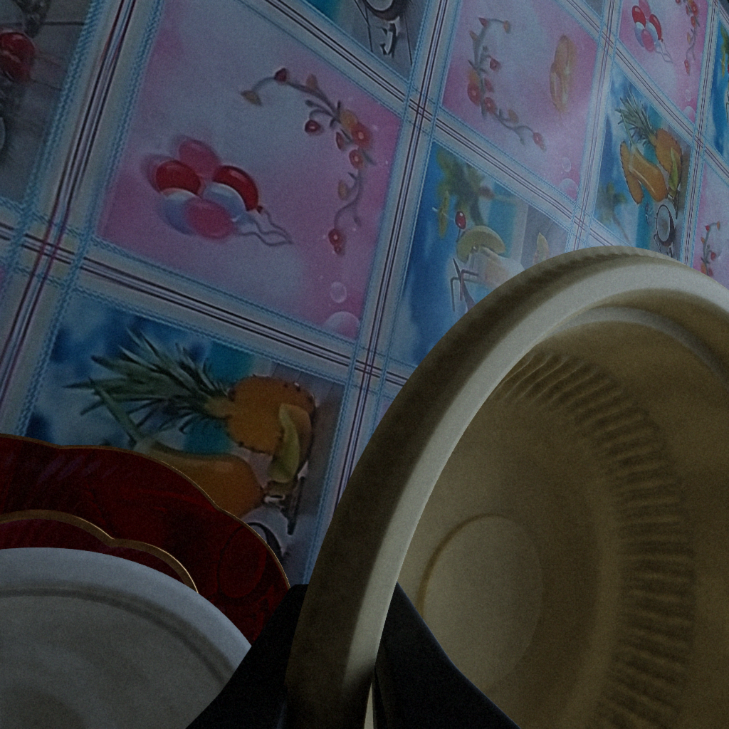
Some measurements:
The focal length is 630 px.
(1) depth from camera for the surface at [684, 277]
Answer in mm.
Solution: 114 mm
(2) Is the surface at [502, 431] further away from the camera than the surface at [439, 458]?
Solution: yes
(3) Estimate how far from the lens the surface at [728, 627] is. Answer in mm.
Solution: 160 mm
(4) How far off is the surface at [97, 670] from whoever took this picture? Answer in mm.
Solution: 199 mm
